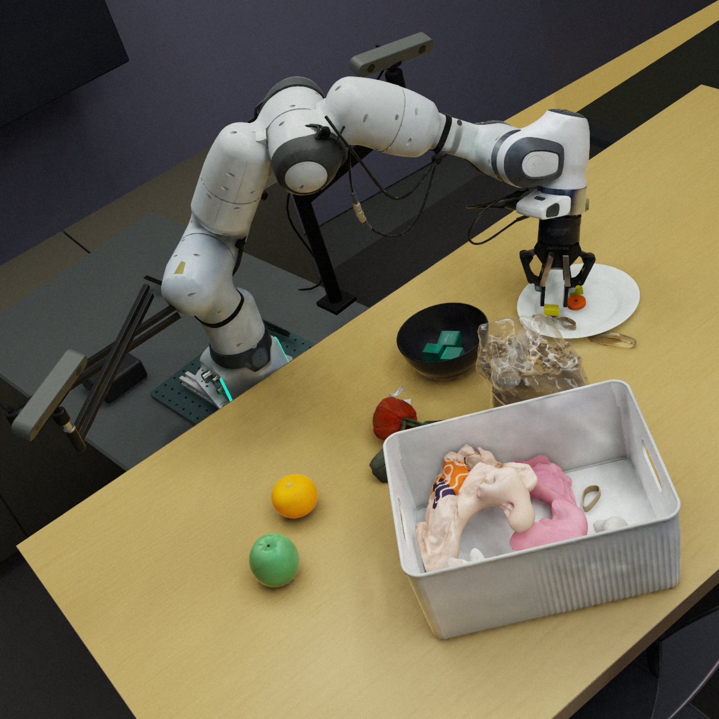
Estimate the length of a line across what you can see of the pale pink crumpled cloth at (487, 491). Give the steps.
Real size ≈ 19.9 cm
Edges: (415, 528), (532, 469)
Size in pixels = √((532 − 415)² + (528 − 469)²) = 131 px
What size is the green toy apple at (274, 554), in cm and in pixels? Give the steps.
Real size ≈ 8.3 cm
Edges: (274, 533), (274, 586)
Size in pixels = 586 − 533 = 53 px
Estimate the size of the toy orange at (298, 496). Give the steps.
Real size ≈ 7.7 cm
Edges: (271, 496), (317, 496)
Size in pixels = 317 − 271 = 46 px
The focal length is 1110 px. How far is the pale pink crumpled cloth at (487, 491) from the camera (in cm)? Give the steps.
Depth = focal length × real size / size in pixels = 1110 × 19.9 / 131 = 168.6 cm
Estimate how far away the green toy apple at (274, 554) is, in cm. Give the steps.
Depth = focal length × real size / size in pixels = 1110 × 8.3 / 53 = 173.8 cm
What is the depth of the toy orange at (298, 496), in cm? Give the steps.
Depth = focal length × real size / size in pixels = 1110 × 7.7 / 46 = 185.8 cm
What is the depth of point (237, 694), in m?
1.606
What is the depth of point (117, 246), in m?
2.909
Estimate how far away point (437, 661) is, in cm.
156.2
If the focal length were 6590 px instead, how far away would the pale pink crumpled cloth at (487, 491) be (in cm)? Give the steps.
Depth = focal length × real size / size in pixels = 6590 × 19.9 / 131 = 1001.1 cm
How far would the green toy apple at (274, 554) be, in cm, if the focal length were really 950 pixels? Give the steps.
Depth = focal length × real size / size in pixels = 950 × 8.3 / 53 = 148.8 cm
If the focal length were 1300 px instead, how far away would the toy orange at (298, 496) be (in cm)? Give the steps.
Depth = focal length × real size / size in pixels = 1300 × 7.7 / 46 = 217.6 cm
